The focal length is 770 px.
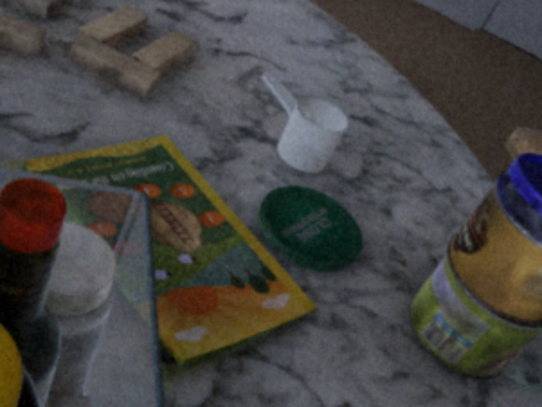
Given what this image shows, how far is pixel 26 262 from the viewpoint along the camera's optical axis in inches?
10.81

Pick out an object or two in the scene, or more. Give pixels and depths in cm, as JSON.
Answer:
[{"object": "wooden block", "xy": [175, 53], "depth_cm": 69.9}]

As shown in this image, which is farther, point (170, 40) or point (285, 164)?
point (170, 40)

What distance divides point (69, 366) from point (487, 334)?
287mm

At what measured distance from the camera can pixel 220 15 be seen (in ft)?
2.668

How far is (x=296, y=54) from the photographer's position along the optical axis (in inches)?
31.90

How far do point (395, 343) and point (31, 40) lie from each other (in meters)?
0.380

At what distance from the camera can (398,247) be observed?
25.10 inches

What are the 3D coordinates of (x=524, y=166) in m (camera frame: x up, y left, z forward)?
(0.025, -0.171, 0.531)

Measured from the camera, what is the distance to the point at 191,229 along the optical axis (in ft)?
1.798

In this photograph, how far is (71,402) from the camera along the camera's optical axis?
0.399 m

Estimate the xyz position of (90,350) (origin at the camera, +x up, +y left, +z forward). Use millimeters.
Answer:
(-76, 93, 390)

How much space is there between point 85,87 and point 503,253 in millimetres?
358

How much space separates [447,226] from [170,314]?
1.011 ft

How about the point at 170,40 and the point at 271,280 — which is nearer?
the point at 271,280

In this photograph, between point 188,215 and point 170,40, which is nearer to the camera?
point 188,215

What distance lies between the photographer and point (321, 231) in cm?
60.9

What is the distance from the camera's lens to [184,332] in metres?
0.466
